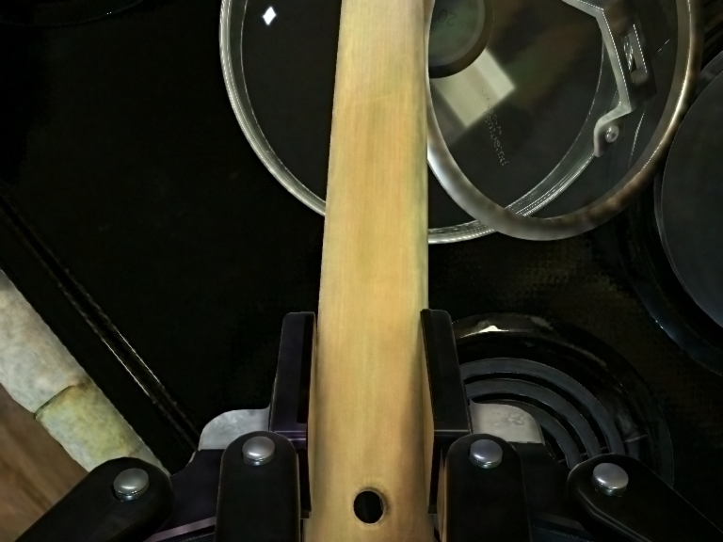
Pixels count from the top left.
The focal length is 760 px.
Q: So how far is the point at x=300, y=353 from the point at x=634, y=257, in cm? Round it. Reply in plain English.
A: As the crow flies, the point at x=300, y=353 to the point at x=634, y=257 is 32cm.
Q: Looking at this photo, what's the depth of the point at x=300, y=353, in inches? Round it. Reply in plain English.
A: From the viewpoint of this photo, the point at x=300, y=353 is 6in away.
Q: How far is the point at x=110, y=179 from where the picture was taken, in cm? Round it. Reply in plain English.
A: The point at x=110, y=179 is at a depth of 42cm.
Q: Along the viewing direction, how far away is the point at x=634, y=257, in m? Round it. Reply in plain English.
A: The z-distance from the camera to the point at x=634, y=257 is 0.42m.
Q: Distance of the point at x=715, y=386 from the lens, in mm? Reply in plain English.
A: The point at x=715, y=386 lies at roughly 430mm from the camera.
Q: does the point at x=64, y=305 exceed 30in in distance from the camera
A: No
